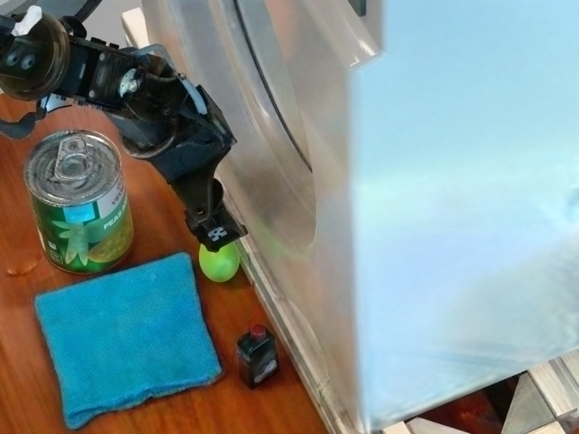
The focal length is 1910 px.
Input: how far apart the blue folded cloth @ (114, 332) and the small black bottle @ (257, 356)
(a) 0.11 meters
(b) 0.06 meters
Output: (a)
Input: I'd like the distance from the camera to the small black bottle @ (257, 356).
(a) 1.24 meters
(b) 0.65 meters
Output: (a)
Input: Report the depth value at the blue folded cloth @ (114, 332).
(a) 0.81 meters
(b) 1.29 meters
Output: (b)
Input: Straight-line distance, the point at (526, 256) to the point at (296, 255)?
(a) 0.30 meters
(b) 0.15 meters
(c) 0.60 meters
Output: (b)
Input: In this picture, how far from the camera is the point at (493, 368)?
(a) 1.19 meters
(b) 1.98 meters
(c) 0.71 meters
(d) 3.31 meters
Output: (a)
